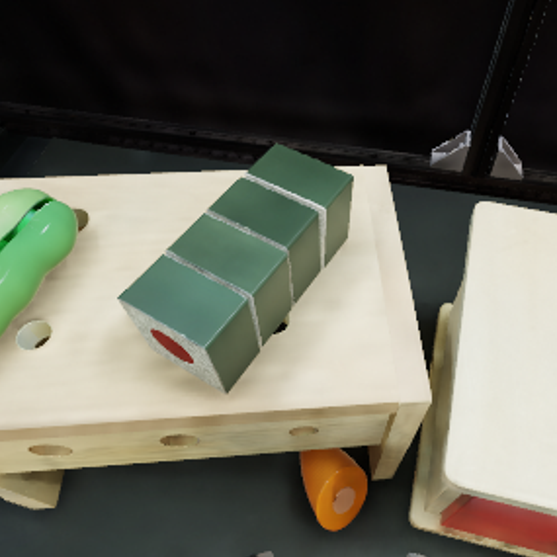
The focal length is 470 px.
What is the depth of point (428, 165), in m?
0.409
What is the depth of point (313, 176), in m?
0.180
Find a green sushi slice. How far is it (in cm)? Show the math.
Pixel: (249, 202)
Opposite edges: (234, 182), (318, 273)
Apparent size = √((318 − 234)² + (273 − 182)²) = 124 px
Actual size ≈ 4.8 cm
Distance = focal length × actual size ÷ apparent size = 470 × 4.8 ÷ 124 = 18.2 cm
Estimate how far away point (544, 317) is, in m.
0.213
